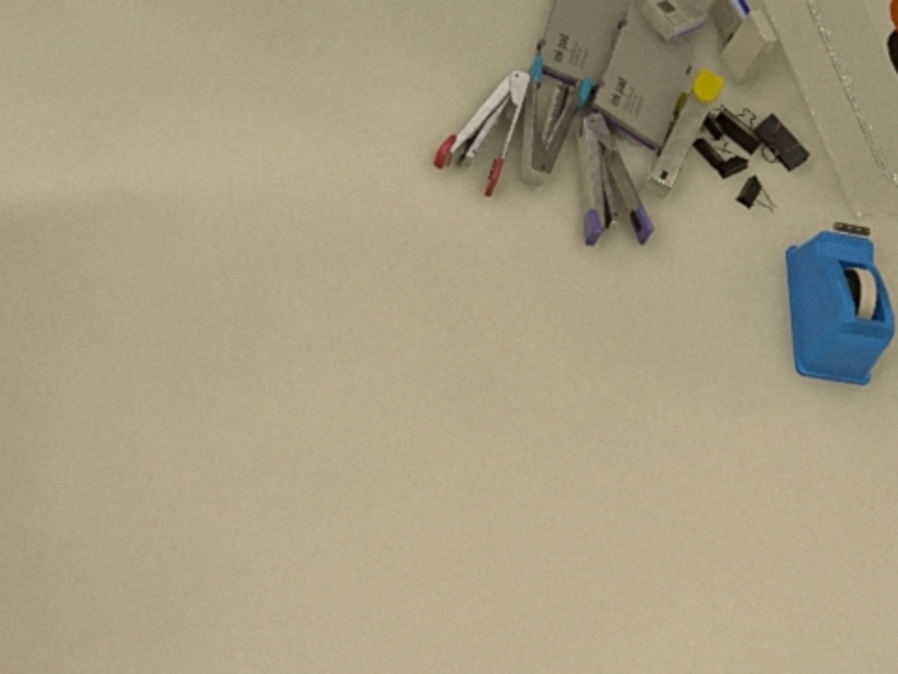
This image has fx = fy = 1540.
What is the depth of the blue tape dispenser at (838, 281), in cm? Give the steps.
Actual size ~ 10.7 cm
Endpoints: (834, 220), (847, 383)
Size in the image = sqrt((847 - 834)**2 + (383 - 220)**2) = 164 px
Depth = focal length * actual size / size in the image = 1540 * 10.7 / 164 = 100.5 cm
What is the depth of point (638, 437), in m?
0.946
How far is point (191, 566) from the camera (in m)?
0.820
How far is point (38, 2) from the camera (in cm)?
94.6
